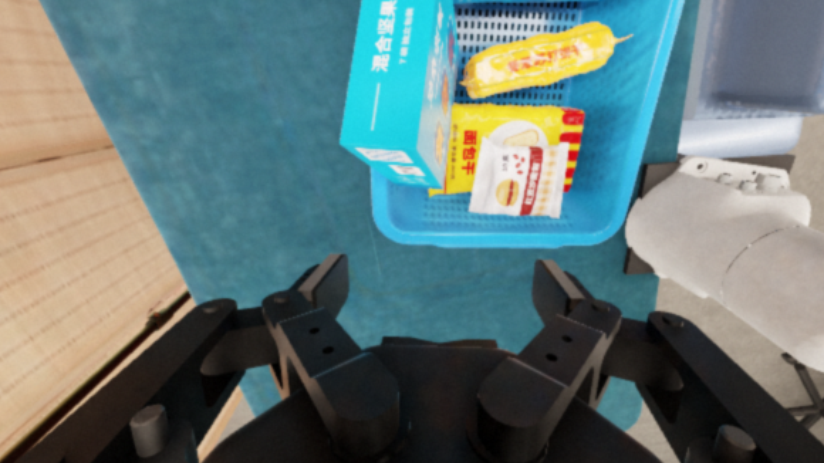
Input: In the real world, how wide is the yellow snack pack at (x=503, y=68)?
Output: My estimate is 1.7in.
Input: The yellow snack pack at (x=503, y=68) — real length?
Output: Probably 6.2in.
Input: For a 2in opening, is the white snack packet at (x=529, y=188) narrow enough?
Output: no
